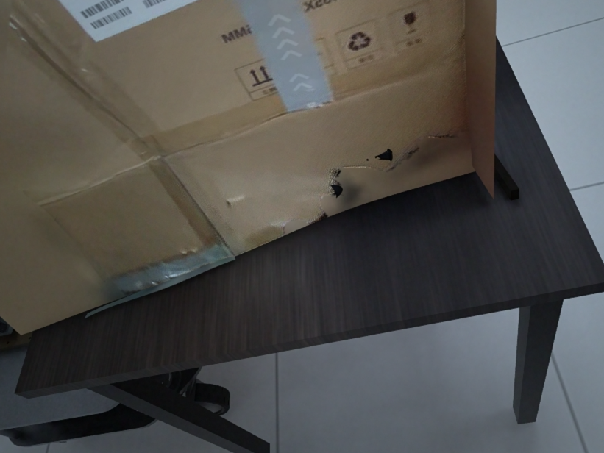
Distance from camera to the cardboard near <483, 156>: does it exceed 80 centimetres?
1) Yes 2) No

2

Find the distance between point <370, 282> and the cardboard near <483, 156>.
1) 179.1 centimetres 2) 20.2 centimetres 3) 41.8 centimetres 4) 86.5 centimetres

2

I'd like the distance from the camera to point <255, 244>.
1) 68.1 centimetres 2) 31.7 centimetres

1

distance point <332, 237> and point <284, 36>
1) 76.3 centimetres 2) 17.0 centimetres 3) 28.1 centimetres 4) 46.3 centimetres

3

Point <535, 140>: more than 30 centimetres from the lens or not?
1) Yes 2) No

1

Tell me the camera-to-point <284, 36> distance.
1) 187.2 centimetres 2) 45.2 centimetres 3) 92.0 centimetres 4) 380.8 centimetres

2

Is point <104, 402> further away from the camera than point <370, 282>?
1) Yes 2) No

1

